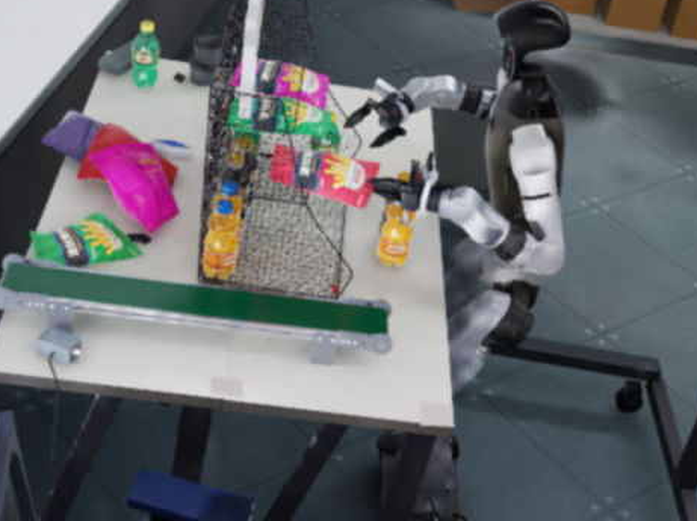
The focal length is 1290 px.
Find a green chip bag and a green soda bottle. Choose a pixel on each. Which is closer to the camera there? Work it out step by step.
Green chip bag: at (73, 248), depth ≈ 240.2 cm
Green soda bottle: at (147, 70), depth ≈ 294.5 cm
Depths: 240.2 < 294.5
Closer: green chip bag
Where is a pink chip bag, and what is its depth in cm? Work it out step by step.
Position in the image: (142, 188)
Edges: (116, 145), (165, 221)
Apparent span = √((165 − 116)² + (221 − 145)²) = 90 px
True span ≈ 18.2 cm
Distance = focal length × true span ÷ apparent span = 1290 × 18.2 ÷ 90 = 260.9 cm
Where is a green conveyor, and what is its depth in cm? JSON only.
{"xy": [272, 311], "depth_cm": 227.9}
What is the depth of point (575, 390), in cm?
359.9
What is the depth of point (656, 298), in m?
4.04
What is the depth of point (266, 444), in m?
3.21
